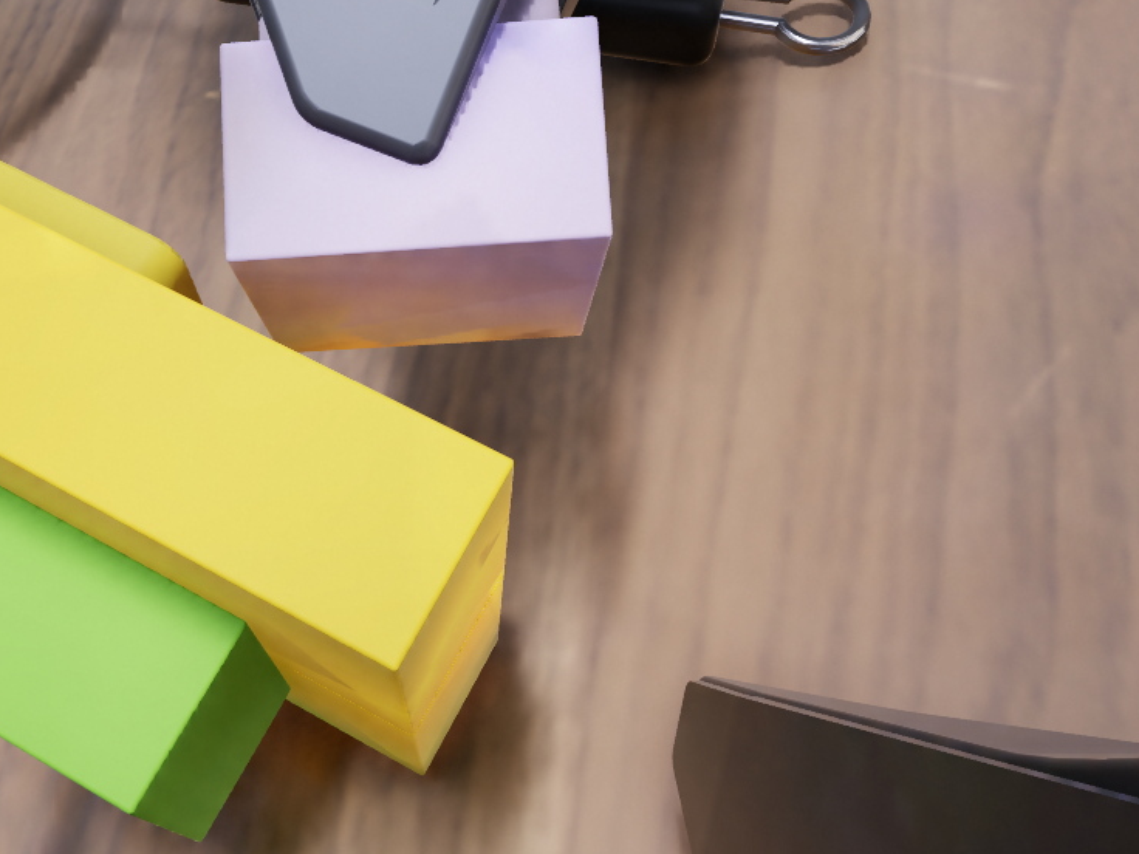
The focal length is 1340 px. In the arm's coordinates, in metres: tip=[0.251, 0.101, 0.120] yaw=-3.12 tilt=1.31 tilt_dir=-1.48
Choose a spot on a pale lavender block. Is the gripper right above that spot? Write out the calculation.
Pale lavender block: pixel (333, 239)
Going straight down, the gripper lands at: (379, 843)
Gap right in the image ≈ 0.014 m (measured parallel to the ground, though from here the point appears left of the landing spot)
Gap up in the image ≈ 0.023 m
Image right, in the arm's axes = (cos(yaw), sin(yaw)) = (cos(-3.12), sin(-3.12)) = (-1.000, -0.022)
Image up, in the arm's axes = (-sin(yaw), cos(yaw)) = (0.022, -1.000)
Move = gap right · image right + gap up · image up = 0.014 · (-1.000, -0.022) + 0.023 · (0.022, -1.000) = (-0.013, -0.023) m
Target = tip + move = (0.251, 0.101) + (-0.013, -0.023) = (0.238, 0.078) m
Distance to move = √((-0.013)² + (-0.023)²) = 0.026 m
Lined up (within 0.02 m)? 0.026 ≥ 0.02, so no
